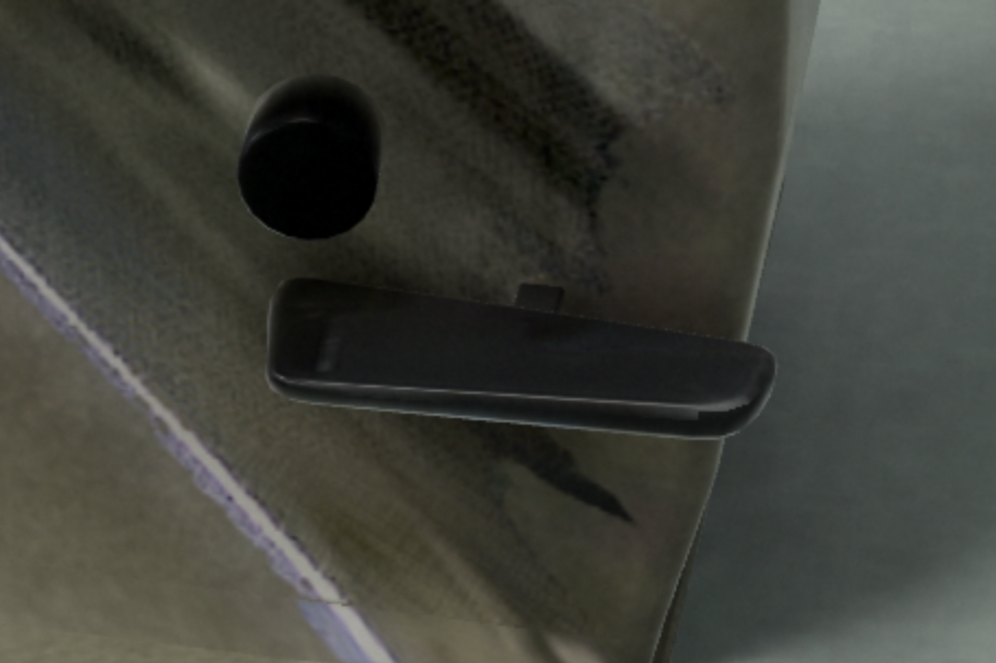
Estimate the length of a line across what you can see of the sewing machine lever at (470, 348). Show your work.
Physical size ≈ 6.5 cm
Endpoints: (267, 329), (774, 377)
Size in pixels = √((774 - 267)² + (377 - 329)²) = 509 px
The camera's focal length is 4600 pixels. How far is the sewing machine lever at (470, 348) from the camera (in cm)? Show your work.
Depth = focal length · physical size / size in pixels = 4600 · 6.5 / 509 = 58.7 cm
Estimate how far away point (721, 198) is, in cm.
58.6
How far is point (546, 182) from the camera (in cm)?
59.0
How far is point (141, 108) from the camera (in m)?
0.599
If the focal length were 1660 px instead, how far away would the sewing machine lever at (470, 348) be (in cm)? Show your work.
Depth = focal length · physical size / size in pixels = 1660 · 6.5 / 509 = 21.2 cm
